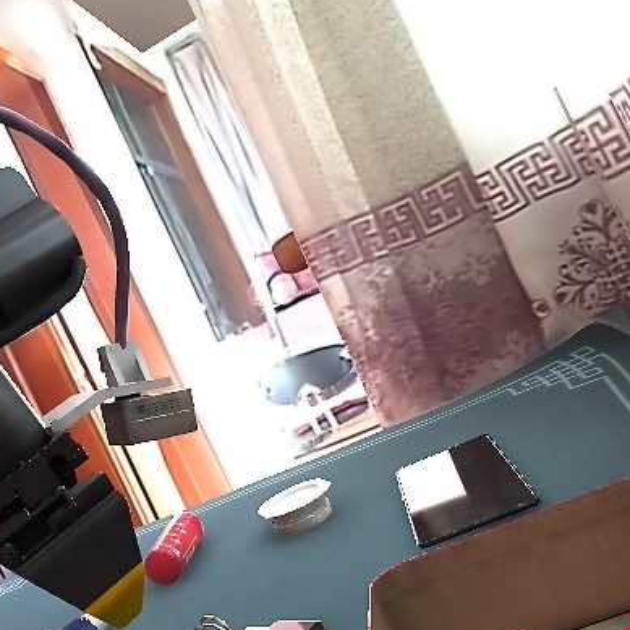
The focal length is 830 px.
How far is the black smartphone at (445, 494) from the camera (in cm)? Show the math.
Real size ≈ 8.1 cm
Edge pixels: (406, 509), (515, 468)
Size in the image = sqrt((515 - 406)^2 + (509 - 468)^2) = 116 px
Distance from the camera = focal length * real size / size in the image = 830 * 8.1 / 116 = 58.0 cm
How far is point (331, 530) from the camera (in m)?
0.656
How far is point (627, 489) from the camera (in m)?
0.365
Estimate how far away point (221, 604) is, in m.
0.619
